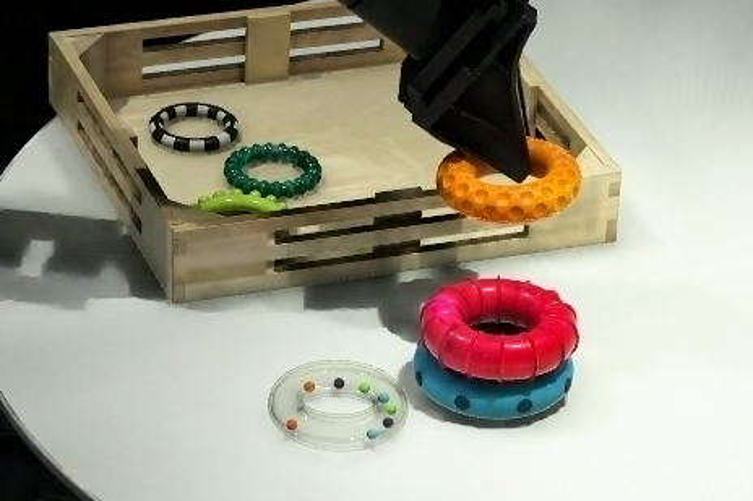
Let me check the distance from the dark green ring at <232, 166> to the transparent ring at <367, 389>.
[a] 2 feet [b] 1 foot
[b] 1 foot
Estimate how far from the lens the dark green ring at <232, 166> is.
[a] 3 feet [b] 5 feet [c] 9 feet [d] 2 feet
[c] 9 feet
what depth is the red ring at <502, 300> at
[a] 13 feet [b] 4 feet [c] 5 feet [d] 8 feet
[d] 8 feet
